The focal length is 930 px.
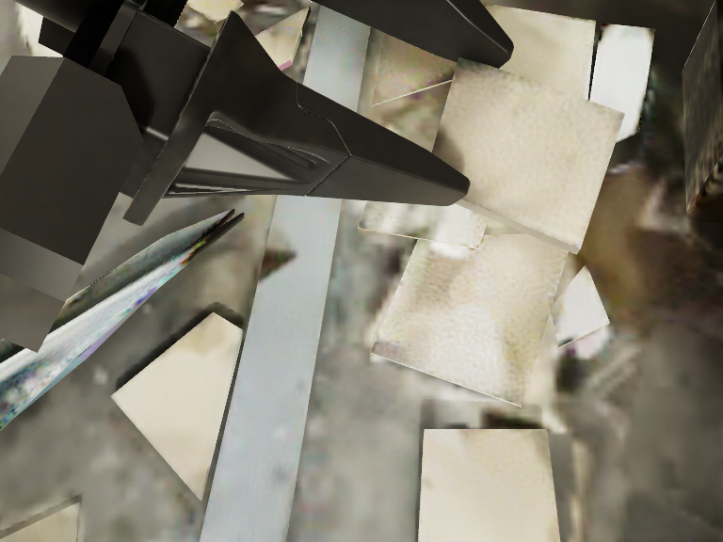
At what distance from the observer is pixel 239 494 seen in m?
0.252

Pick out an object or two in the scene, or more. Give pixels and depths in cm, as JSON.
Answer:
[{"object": "cream card", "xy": [493, 133], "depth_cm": 23.8}, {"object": "flat blue-grey bar", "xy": [244, 513], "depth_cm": 25.0}]

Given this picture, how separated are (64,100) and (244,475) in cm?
12.7

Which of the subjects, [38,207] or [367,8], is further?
[367,8]

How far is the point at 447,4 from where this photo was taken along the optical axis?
9.07 inches

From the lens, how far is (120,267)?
0.277 metres

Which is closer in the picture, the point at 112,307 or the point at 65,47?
the point at 65,47

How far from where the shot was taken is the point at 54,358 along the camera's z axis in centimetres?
26.2

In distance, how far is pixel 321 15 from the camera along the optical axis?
0.315 meters

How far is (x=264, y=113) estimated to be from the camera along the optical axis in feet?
0.634

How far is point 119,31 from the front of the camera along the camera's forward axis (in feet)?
0.577

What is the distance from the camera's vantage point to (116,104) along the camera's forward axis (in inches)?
6.50

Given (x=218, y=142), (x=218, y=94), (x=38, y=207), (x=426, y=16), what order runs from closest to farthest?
1. (x=38, y=207)
2. (x=218, y=94)
3. (x=218, y=142)
4. (x=426, y=16)

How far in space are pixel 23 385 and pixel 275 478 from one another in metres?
0.075

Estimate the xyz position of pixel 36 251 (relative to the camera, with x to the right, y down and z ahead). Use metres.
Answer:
(-0.054, -0.003, 0.154)

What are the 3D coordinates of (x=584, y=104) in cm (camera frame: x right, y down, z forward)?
(5.7, -4.3, 24.0)

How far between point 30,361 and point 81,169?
120 millimetres

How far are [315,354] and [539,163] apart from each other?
84mm
